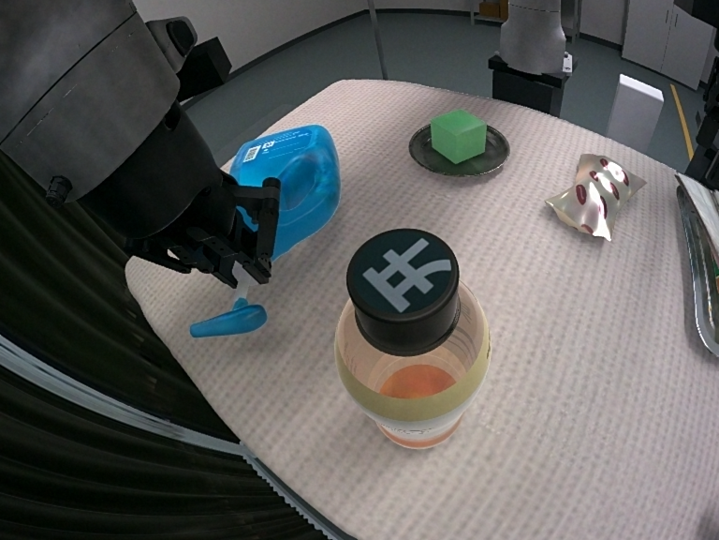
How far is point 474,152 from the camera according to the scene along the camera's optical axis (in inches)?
15.61

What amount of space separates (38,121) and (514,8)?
0.726 m

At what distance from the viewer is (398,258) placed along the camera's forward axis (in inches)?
3.26

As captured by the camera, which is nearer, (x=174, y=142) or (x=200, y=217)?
(x=174, y=142)

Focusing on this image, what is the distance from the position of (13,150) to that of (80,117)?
0.121ft

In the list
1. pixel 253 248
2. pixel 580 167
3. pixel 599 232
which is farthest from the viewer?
pixel 580 167

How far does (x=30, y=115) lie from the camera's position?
0.202 feet

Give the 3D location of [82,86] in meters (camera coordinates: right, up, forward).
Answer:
(-0.098, 0.065, 0.071)

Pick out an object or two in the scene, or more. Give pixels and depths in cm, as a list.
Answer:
- shiny packet (591, 190): 28.5 cm
- plate (489, 164): 39.2 cm
- orange drink bottle (449, 371): 9.1 cm
- green cube (456, 144): 37.3 cm

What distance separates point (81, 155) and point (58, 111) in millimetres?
22

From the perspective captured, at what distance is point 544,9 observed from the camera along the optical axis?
40.0 centimetres

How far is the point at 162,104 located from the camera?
10.7cm

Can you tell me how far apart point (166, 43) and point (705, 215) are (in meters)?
0.545

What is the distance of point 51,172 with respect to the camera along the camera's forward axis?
0.275 feet

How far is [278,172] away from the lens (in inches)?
12.53

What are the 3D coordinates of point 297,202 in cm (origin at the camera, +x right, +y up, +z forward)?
(-6.8, 7.4, 34.4)

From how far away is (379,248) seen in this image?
3.38 inches

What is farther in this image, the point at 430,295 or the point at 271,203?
the point at 271,203
